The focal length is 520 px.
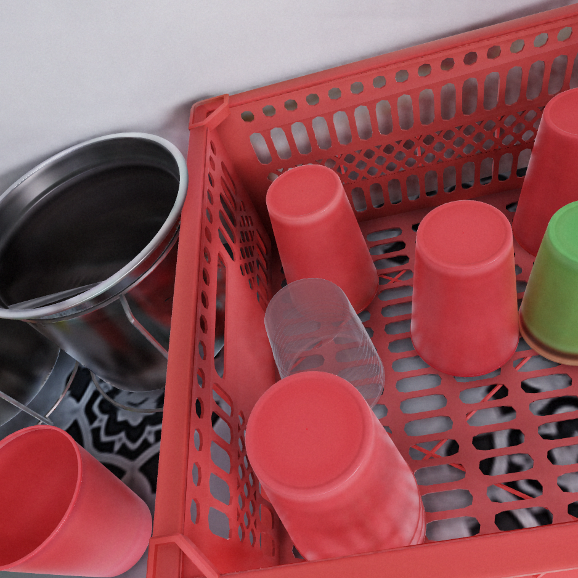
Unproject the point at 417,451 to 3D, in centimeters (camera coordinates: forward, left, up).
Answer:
(34.0, -8.4, -10.6)

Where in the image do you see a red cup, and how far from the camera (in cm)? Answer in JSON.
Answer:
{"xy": [48, 526], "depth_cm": 34.1}

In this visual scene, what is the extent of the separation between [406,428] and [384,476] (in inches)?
5.69

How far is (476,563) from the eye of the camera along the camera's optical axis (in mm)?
173

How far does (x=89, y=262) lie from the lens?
1.458ft

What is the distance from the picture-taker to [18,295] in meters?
0.372

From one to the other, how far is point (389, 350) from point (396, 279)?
0.067m

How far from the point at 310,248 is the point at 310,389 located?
15.4 centimetres

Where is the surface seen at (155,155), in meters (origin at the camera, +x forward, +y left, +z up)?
(0.377, 0.096, 0.096)

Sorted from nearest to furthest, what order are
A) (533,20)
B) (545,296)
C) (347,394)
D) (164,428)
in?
(347,394) < (164,428) < (545,296) < (533,20)

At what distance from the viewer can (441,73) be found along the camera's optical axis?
1.170 feet

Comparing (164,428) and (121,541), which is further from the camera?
(121,541)

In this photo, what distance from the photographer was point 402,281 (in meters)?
0.415

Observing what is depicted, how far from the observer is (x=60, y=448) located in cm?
32.4

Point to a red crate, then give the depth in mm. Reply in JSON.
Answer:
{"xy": [182, 564], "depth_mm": 200}

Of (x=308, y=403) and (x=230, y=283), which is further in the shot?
(x=230, y=283)

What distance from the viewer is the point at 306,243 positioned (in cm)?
34.9

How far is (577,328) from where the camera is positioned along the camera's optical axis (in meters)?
0.311

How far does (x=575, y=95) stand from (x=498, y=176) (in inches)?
5.08
